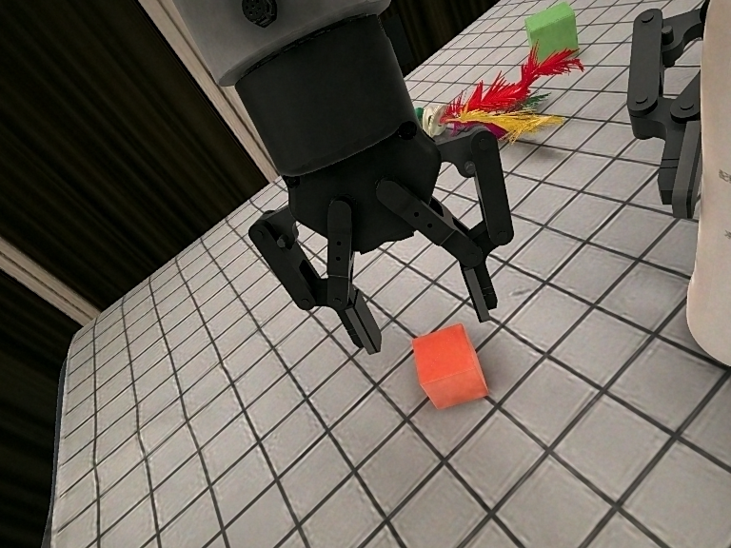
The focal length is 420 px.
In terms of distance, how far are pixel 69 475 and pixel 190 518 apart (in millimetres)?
180

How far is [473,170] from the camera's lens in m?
0.201

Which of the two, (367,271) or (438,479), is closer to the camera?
(438,479)

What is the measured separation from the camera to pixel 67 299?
0.881 m

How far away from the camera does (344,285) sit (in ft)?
0.777

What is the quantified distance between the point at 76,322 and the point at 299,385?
2.609ft

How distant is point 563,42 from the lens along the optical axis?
0.501 m

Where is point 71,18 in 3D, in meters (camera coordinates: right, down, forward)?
(-0.507, -0.441, 0.719)

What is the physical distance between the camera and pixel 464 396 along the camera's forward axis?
0.869ft

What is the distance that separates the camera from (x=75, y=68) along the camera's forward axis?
2.460 feet

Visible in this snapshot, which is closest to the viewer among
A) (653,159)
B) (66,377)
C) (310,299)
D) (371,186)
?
(371,186)

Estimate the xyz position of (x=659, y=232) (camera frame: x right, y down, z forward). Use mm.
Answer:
(206, -29, 292)

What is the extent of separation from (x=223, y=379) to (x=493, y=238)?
29.0 centimetres

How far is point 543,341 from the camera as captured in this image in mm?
275

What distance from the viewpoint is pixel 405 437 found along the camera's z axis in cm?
27.2
